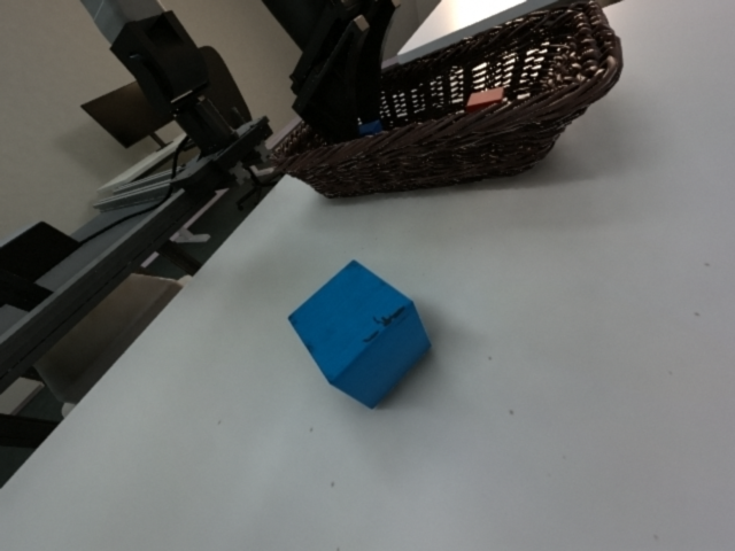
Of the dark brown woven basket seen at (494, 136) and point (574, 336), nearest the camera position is point (574, 336).
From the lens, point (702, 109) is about 179 mm away.
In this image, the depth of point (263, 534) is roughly 116 mm.
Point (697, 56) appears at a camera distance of 219 mm.
